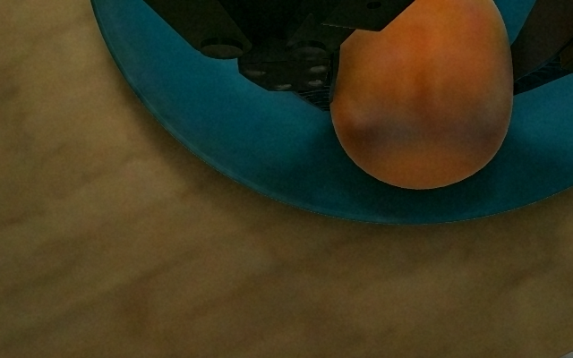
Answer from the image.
[INFO] pixel [213, 15] z-depth: 9.7 cm
[INFO] camera depth of pixel [127, 246]: 20.2 cm
[INFO] distance between pixel [127, 246] and pixel [454, 235]: 13.0 cm
[INFO] distance from camera to pixel [29, 331]: 20.0 cm
[INFO] pixel [534, 23] depth: 14.5 cm
[INFO] measured depth of pixel [454, 235]: 19.5 cm
[INFO] pixel [26, 308] z distance from camera: 20.1 cm
